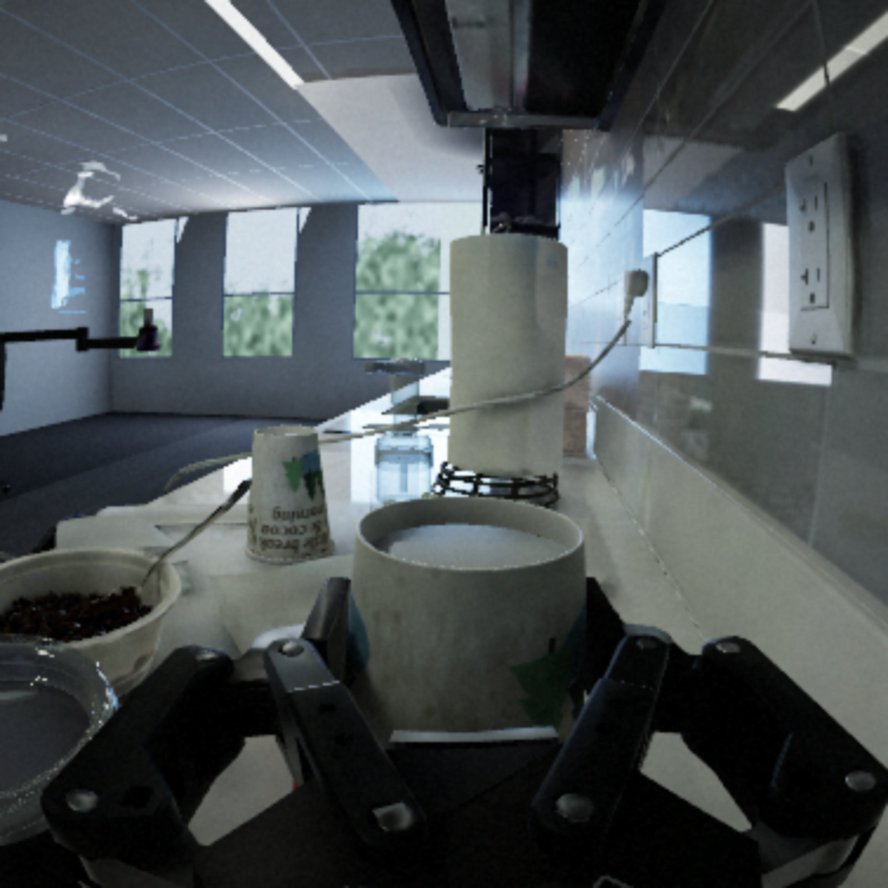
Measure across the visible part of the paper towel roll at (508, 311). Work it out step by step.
True size ≈ 19.3 cm
Edge pixels: (508, 233), (508, 397)
Size in the image = 397 - 233 = 164 px
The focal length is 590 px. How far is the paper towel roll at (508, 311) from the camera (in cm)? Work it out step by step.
Depth = focal length × true size / size in the image = 590 × 19.3 / 164 = 69.4 cm
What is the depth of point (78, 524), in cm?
49.9
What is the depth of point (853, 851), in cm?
7.0
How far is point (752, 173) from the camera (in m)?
0.355
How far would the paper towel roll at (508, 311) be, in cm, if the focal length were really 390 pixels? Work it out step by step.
Depth = focal length × true size / size in the image = 390 × 19.3 / 164 = 45.9 cm
